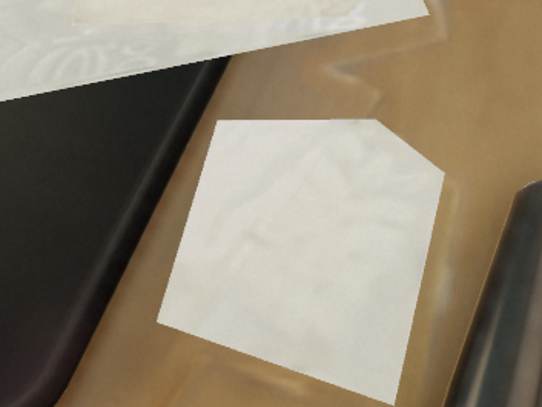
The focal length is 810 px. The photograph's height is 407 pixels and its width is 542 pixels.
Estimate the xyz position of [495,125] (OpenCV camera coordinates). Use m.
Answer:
(0.045, -0.016, 0.164)

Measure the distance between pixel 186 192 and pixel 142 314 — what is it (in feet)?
0.092

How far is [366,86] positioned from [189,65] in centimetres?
3.8

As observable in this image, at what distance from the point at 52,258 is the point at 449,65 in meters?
0.092

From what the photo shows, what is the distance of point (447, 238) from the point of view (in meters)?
0.145

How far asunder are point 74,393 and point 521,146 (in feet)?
0.313

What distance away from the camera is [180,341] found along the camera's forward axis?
0.443 ft

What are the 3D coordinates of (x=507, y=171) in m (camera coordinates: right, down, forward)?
(0.045, -0.006, 0.155)

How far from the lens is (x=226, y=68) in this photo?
7.05 inches

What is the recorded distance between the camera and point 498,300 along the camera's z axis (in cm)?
12.1

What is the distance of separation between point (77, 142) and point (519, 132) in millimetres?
88

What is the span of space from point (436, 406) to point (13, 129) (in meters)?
0.101

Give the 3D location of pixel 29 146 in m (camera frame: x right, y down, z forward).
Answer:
(-0.048, -0.011, 0.164)

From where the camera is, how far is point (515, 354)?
11.3 centimetres

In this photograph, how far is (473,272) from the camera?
0.140 m

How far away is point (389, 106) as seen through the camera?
16.9 centimetres

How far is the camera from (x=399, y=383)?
12.7 cm

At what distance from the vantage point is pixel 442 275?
0.460 feet
